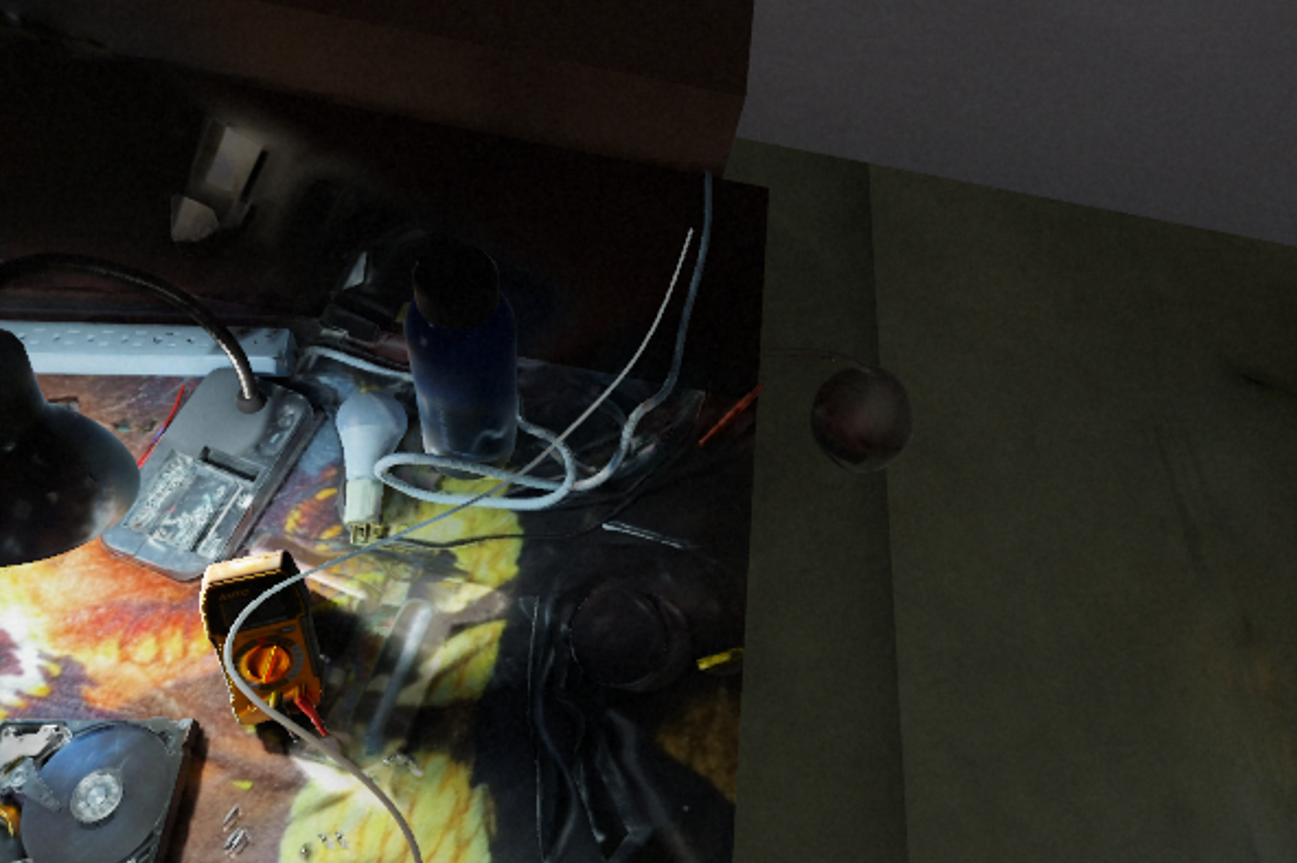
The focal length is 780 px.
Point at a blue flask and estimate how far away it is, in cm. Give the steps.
Location: (474, 417)
Edges: (414, 386), (516, 378)
Span in pixels = sqrt((516 - 414)^2 + (386 - 378)^2) = 102 px
Physical span: about 8.1 cm
Distance = focal length * physical span / span in pixels = 780 * 8.1 / 102 = 61.9 cm
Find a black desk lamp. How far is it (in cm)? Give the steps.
Location: (53, 480)
Edges: (98, 542), (141, 269)
Span in pixels = sqrt((141 - 98)^2 + (542 - 269)^2) = 276 px
Physical span: about 18.5 cm
Distance = focal length * physical span / span in pixels = 780 * 18.5 / 276 = 52.3 cm
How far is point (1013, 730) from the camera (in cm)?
137.4
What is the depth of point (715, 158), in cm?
103.4
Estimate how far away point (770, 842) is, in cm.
122.9
